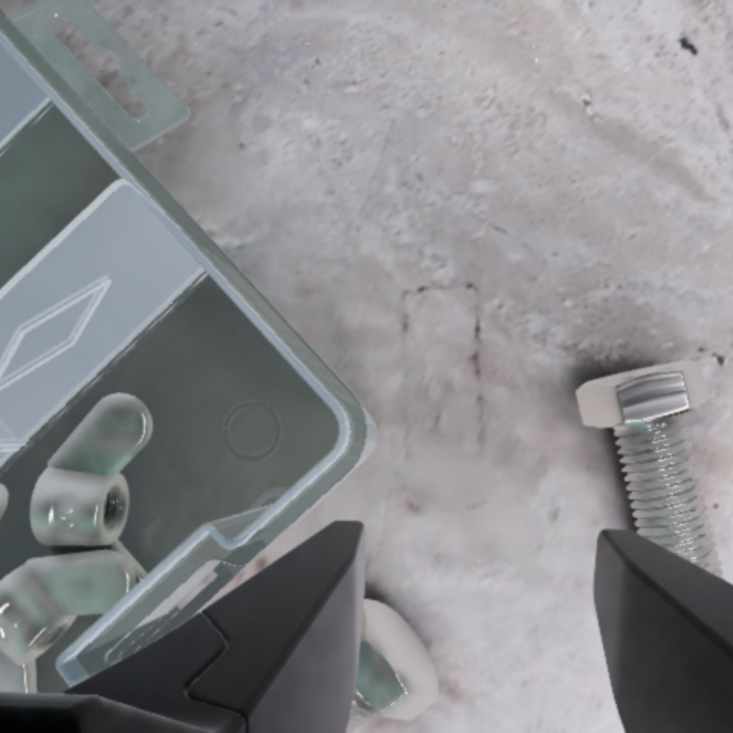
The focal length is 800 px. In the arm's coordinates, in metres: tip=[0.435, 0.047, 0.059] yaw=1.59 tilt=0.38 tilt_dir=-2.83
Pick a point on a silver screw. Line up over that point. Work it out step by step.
Silver screw: pixel (661, 500)
Spot straight below the gripper: (492, 513)
Offset right in the picture ~ 0.035 m
Offset up in the picture ~ 0.006 m
Picture right, in the arm's axes = (cos(yaw), sin(yaw)) = (cos(1.59), sin(1.59)) = (-0.019, 1.000)
Picture up, in the arm's axes = (-sin(yaw), cos(yaw)) = (-1.000, -0.019)
Move = offset right * picture right + offset up * picture up = 0.035 * (-0.019, 1.000) + 0.006 * (-1.000, -0.019) = (-0.007, 0.035) m
New position = tip + move = (0.435, 0.047) + (-0.007, 0.035) = (0.428, 0.082) m
Length of the move = sqrt((-0.007)**2 + 0.035**2) = 0.036 m
Lined up before the move (within 0.02 m)? 0.036 >= 0.02, so no
